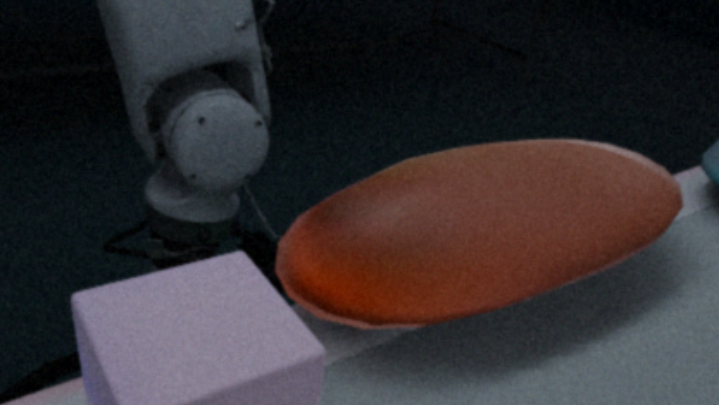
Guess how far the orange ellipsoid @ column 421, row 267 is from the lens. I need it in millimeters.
132
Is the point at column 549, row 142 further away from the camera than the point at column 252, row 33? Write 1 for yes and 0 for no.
0
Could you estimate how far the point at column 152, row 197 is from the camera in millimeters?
498
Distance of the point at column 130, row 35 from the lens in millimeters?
407
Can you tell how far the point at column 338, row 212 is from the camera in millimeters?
152
